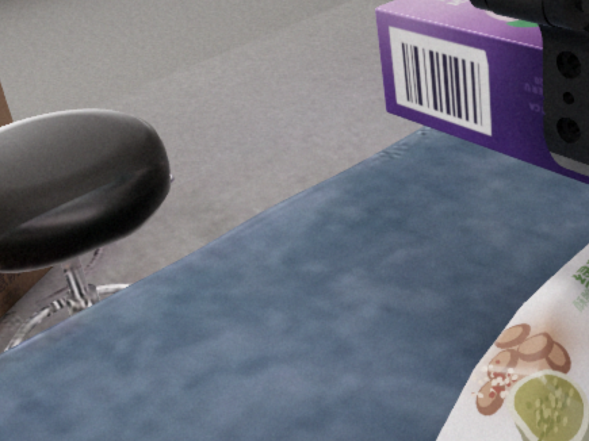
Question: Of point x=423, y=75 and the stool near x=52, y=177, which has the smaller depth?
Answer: point x=423, y=75

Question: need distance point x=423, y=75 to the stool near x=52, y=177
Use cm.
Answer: 94.4 cm

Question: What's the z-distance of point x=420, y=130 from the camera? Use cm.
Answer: 44.3 cm

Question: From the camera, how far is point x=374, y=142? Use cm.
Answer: 212.4 cm

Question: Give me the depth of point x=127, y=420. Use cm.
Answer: 29.3 cm

